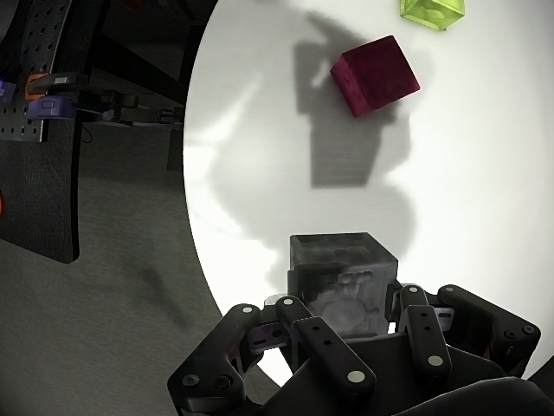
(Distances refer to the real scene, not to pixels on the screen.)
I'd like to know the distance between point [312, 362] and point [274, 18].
Around 28.8 cm, point to point.
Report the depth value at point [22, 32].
Approximately 19.3 cm.
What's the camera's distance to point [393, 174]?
Estimated at 26.8 cm.
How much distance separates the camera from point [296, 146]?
Looks like 26.2 cm.
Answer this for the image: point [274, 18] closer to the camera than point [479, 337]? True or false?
False
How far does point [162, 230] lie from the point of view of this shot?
Estimated at 105.7 cm.
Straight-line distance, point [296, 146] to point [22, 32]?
About 39.5 cm, straight-line.
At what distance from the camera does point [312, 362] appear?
8.1 cm from the camera.
